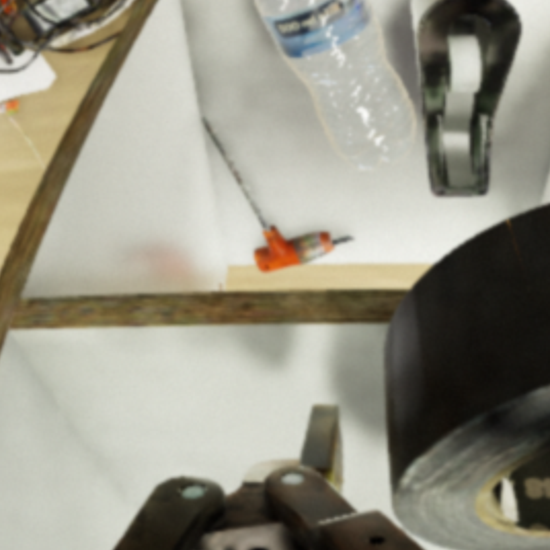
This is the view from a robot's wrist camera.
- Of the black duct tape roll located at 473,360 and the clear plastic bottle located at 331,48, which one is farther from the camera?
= clear plastic bottle
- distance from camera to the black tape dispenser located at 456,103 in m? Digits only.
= 0.400
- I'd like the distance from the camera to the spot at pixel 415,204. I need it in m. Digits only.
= 0.535
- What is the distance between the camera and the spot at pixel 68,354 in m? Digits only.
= 0.196
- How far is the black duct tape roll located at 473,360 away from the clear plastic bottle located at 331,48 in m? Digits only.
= 0.279
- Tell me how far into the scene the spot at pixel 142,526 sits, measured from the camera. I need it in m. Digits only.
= 0.099
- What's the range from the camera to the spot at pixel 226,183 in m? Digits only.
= 0.531
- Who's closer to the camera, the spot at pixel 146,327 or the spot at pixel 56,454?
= spot at pixel 146,327
